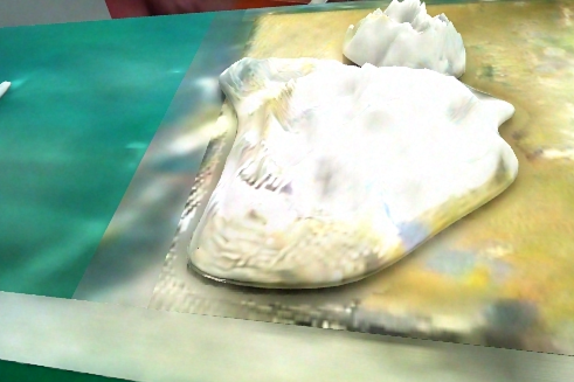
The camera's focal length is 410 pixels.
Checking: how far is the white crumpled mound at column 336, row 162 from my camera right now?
24.6 cm.
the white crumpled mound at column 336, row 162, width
16.3 cm.
